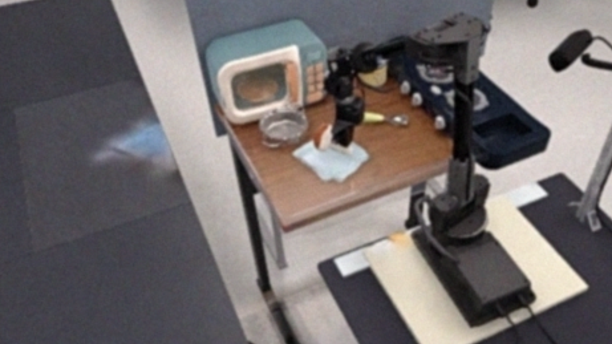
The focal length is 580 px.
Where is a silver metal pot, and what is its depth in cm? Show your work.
Position in the image: (282, 121)
Endpoints: (263, 133), (307, 121)
Size in the image = √((307 − 263)² + (133 − 121)²) = 46 px
Actual size ≈ 9.7 cm
Distance = focal length × actual size / size in the image = 580 × 9.7 / 46 = 122.3 cm
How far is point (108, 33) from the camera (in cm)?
139.9
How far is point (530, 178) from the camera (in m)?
2.110
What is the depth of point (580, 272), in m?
0.990
